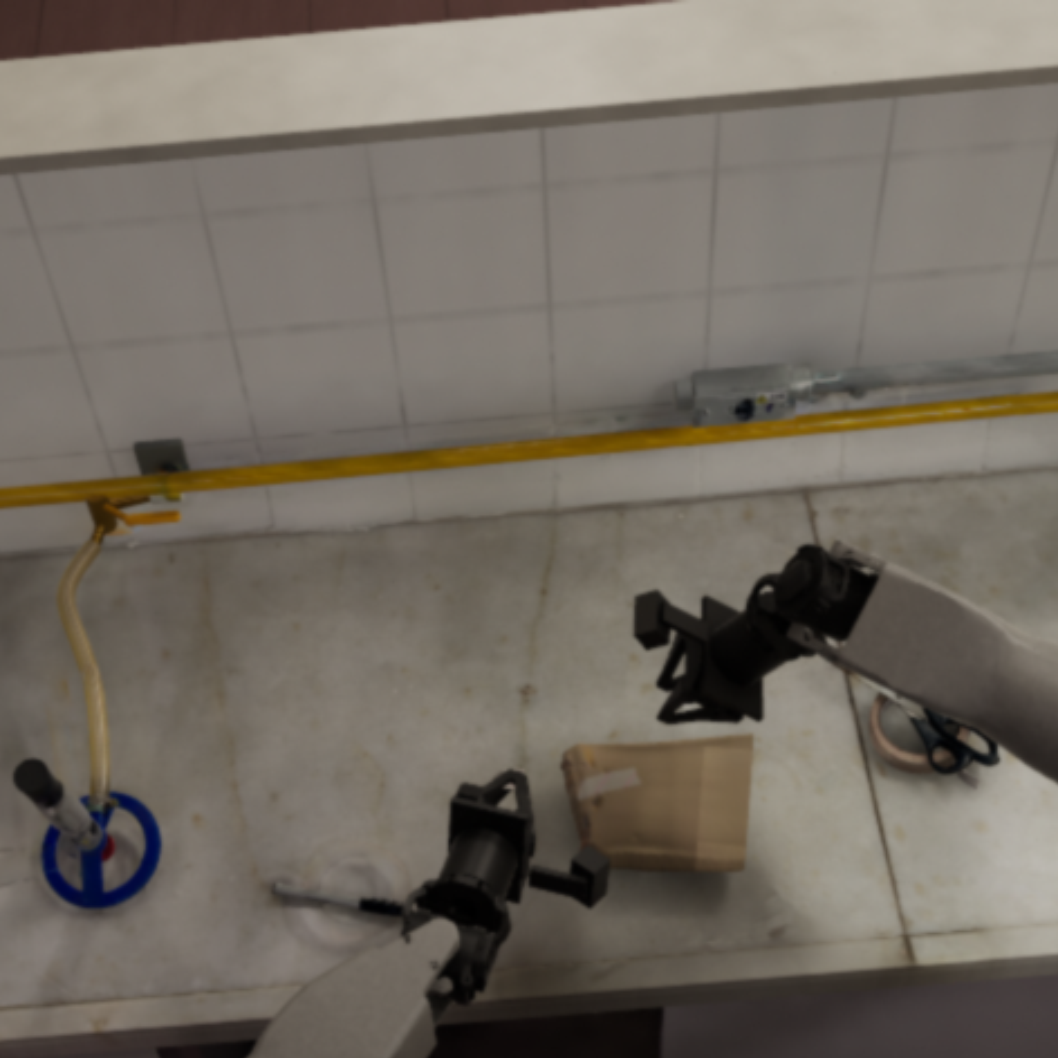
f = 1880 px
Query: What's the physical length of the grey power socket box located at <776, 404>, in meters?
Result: 0.14
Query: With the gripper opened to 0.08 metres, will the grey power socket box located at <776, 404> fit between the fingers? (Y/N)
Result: Y.
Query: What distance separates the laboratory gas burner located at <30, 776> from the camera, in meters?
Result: 1.61
